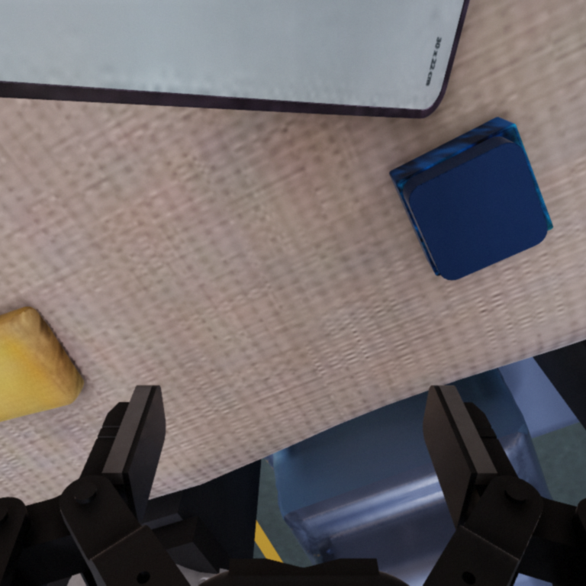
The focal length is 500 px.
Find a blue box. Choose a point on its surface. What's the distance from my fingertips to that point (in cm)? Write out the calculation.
Where the fingertips would meet: at (294, 394), depth ~ 16.7 cm
Blue box: at (457, 185), depth ~ 25.1 cm
Forward = object depth - fingertip depth = 25.1 - 16.7 = 8.4 cm
Right of the fingertips ~ 8.5 cm
Down from the fingertips ~ -8.8 cm
Total distance = sqrt(forward**2 + right**2 + down**2) = sqrt(8.4**2 + 8.5**2 + (-8.8)**2) = 14.8 cm
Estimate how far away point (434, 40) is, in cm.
21.8
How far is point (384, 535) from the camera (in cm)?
47.1
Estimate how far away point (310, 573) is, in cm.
10.3
